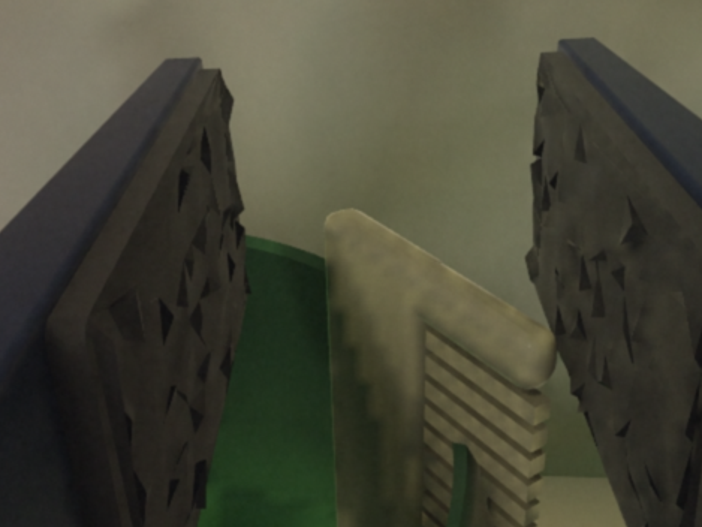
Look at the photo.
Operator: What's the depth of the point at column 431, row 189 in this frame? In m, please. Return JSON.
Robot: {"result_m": 0.17}
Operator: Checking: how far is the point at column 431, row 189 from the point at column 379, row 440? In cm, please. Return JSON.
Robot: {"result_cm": 8}
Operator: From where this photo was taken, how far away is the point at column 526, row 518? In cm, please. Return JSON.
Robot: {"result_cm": 8}
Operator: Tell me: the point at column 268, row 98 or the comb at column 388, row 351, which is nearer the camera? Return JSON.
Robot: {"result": "comb at column 388, row 351"}
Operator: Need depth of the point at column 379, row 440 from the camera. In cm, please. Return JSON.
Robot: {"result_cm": 9}
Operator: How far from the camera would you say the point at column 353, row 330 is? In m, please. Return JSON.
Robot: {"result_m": 0.09}
